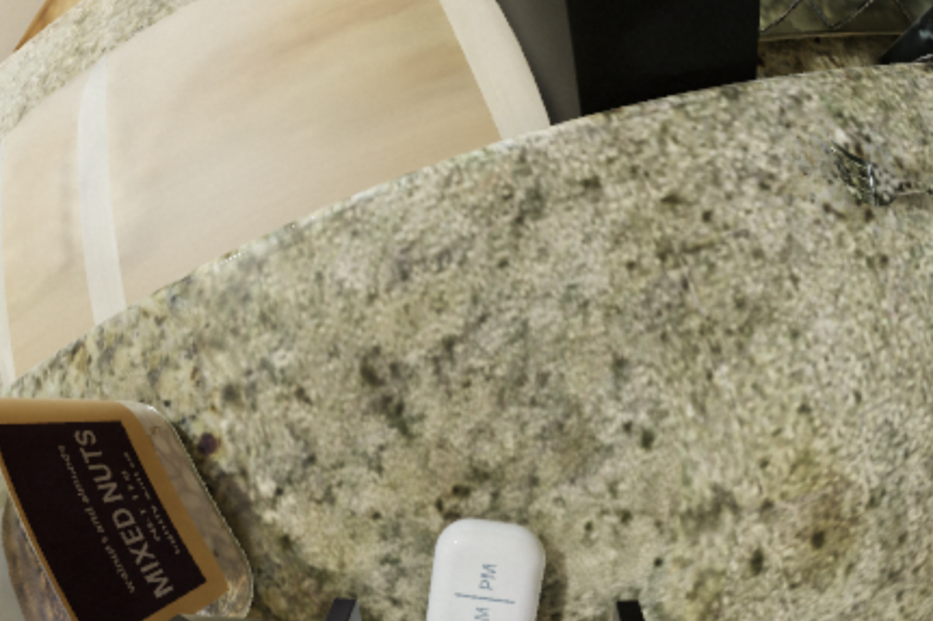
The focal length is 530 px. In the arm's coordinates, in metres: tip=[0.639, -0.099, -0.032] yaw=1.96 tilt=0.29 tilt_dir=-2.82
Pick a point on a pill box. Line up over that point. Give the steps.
Pill box: pixel (488, 572)
Where the gripper would land: (487, 569)
Error right in the image ≈ 0.000 m
Error up in the image ≈ -0.001 m
Image right, in the arm's axes = (cos(yaw), sin(yaw)) = (cos(1.96), sin(1.96)) = (-0.379, 0.925)
Image up, in the arm's axes = (-sin(yaw), cos(yaw)) = (-0.925, -0.379)
Move = error right × image right + error up × image up = 0.000 × (-0.379, 0.925) + (-0.001) × (-0.925, -0.379) = (0.001, 0.000) m
Target = tip + move = (0.639, -0.099) + (0.001, 0.000) = (0.640, -0.099) m
Distance to move = √(0.001² + 0.000²) = 0.001 m
Lined up before moving (within 0.02 m)? 0.001 < 0.02, so yes
